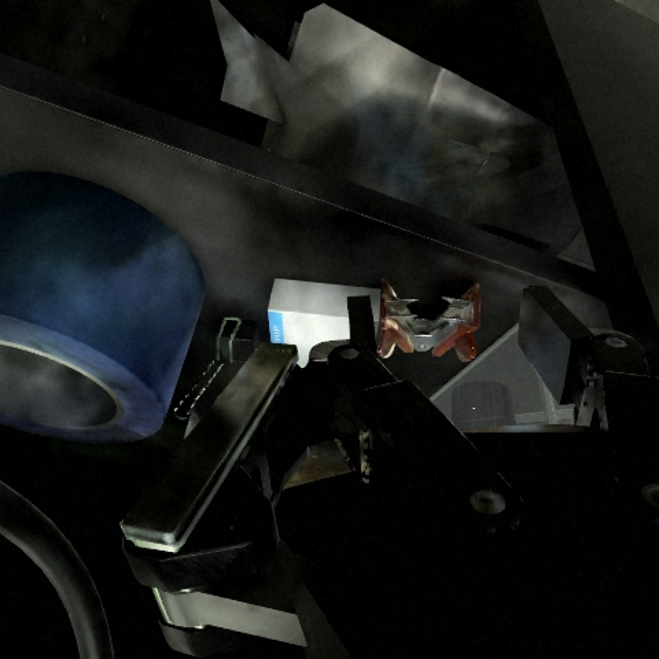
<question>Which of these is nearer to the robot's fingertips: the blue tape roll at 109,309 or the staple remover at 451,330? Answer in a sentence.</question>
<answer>Between the blue tape roll at 109,309 and the staple remover at 451,330, the closer to the fingers is the staple remover.</answer>
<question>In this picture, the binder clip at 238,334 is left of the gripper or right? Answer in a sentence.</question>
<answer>The lateral correction needed for the binder clip at 238,334 is to the left.</answer>
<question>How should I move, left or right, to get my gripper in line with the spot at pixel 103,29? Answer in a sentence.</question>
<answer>Measured against the claw, the spot at pixel 103,29 lies left.</answer>
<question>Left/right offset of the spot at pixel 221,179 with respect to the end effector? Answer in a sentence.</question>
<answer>The TCP must translate sideways to align with the spot at pixel 221,179, by 0.084 m to the left.</answer>
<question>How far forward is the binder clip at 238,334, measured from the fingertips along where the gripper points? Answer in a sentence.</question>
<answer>For the fingertips to be even with the binder clip at 238,334, the arm must advance 0.081 m.</answer>
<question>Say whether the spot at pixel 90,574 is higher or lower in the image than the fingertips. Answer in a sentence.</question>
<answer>The spot at pixel 90,574 is lower in the image.</answer>
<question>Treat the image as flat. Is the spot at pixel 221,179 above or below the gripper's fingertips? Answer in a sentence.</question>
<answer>In the image, the spot at pixel 221,179 is above the gripper's fingertips.</answer>
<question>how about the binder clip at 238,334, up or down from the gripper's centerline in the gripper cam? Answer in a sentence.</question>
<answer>In the camera picture, the vertical way to aim at the binder clip at 238,334 is down.</answer>
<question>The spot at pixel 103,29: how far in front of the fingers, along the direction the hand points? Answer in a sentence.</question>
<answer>The along-axis distance from the fingertips to the spot at pixel 103,29 works out to 0.228 m.</answer>
